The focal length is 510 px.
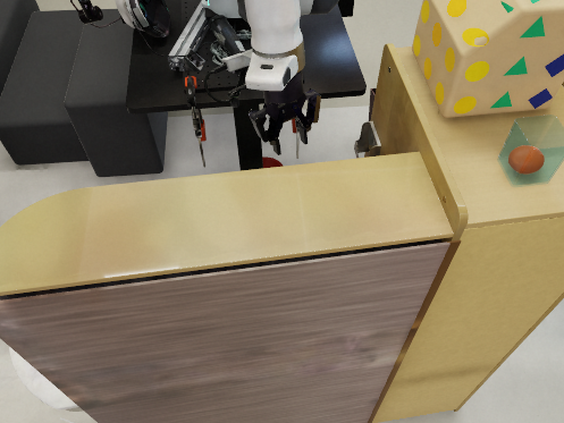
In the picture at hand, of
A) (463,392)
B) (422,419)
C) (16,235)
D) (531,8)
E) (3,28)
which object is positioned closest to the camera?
(531,8)

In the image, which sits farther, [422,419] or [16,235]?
[422,419]

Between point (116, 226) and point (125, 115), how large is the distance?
1.201 meters

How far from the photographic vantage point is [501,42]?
0.664 m

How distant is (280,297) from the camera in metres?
0.722

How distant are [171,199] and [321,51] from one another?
0.824 m

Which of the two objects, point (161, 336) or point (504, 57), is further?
point (161, 336)

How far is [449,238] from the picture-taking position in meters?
0.681

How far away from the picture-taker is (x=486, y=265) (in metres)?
0.751

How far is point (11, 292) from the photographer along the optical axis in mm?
627

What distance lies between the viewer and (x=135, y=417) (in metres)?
1.054

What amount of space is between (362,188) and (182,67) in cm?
76.4

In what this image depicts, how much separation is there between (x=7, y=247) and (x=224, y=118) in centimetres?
164.5

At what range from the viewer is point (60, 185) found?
2.019 m

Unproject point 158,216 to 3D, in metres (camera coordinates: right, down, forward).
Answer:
(-0.167, 0.006, 0.690)

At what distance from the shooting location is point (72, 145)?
200.1 centimetres

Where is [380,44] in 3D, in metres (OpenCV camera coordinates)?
(0.503, -0.849, 2.558)
